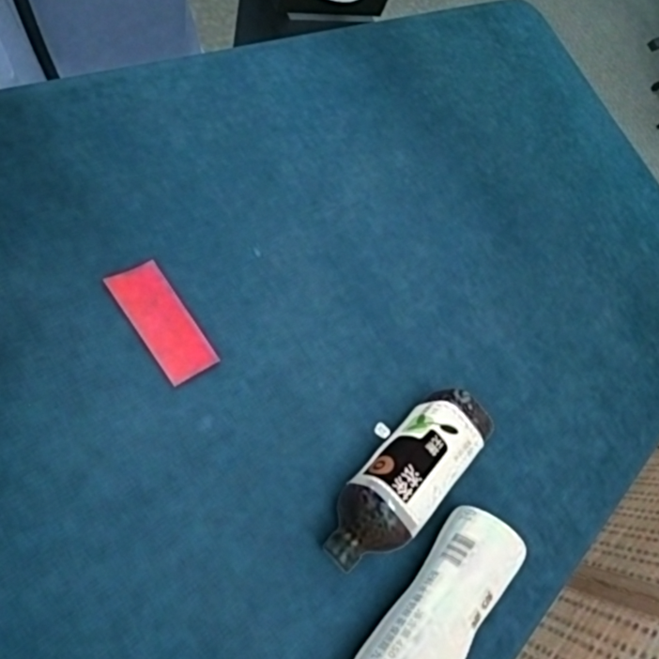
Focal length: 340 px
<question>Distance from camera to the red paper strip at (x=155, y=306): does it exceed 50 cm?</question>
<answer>No</answer>
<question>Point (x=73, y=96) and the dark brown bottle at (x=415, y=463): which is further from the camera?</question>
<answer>Point (x=73, y=96) is the farther one.</answer>
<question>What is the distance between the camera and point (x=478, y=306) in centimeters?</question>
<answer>I'd say 45.8 cm.</answer>
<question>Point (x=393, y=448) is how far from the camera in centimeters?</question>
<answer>That's 29.4 cm.</answer>
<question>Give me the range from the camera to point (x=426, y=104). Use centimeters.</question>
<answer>Its depth is about 55.0 cm.</answer>
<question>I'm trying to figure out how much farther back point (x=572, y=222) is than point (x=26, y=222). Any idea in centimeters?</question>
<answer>Approximately 33.1 cm.</answer>
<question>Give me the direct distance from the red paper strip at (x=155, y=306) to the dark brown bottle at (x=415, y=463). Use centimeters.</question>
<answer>26.1 cm</answer>
